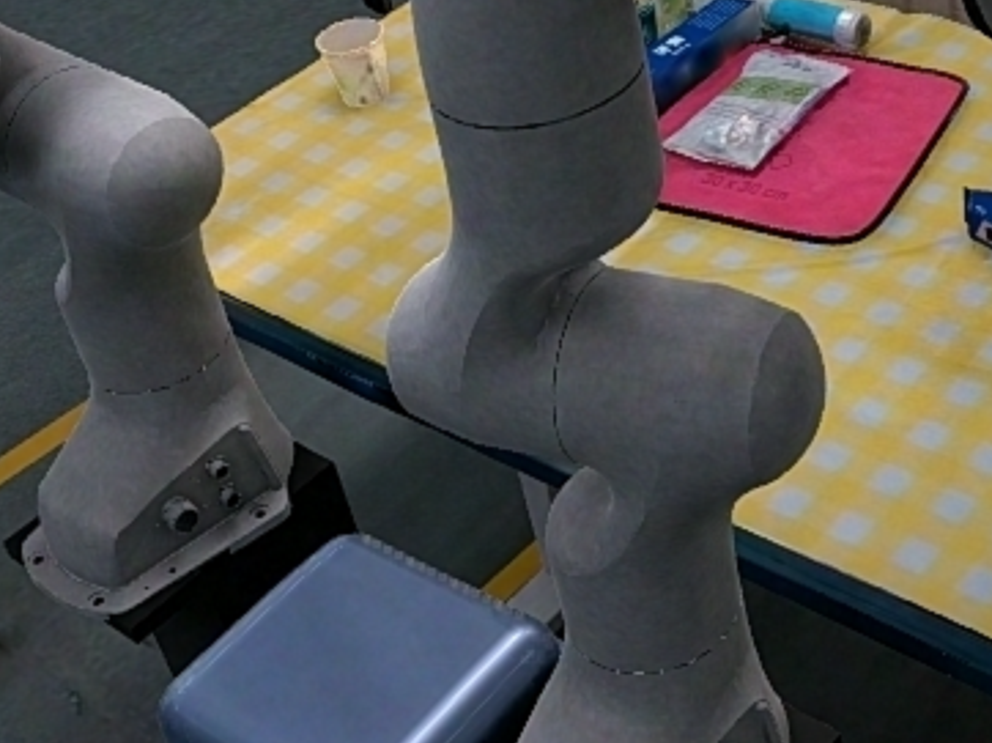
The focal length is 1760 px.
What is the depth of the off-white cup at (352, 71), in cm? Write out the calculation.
True size ~ 9.8 cm
Opposite edges: (347, 19), (356, 106)
Apparent size = sqrt((356 - 347)**2 + (106 - 19)**2) = 87 px
Distance from the camera = focal length * true size / apparent size = 1760 * 9.8 / 87 = 198.3 cm
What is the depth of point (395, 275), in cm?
165.2
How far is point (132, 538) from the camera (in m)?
1.325
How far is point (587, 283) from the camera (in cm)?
95.2
